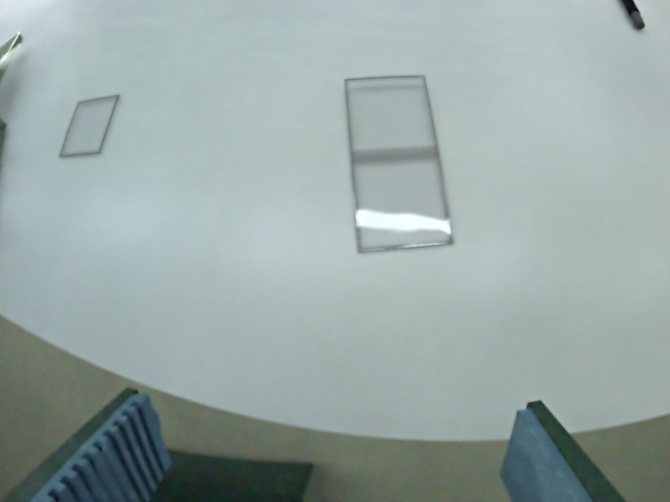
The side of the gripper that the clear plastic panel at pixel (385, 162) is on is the right.
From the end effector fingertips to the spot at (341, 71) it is twenty-one centimetres.
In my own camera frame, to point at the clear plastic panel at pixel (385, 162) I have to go up.
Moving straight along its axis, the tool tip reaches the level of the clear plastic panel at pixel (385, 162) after fourteen centimetres.
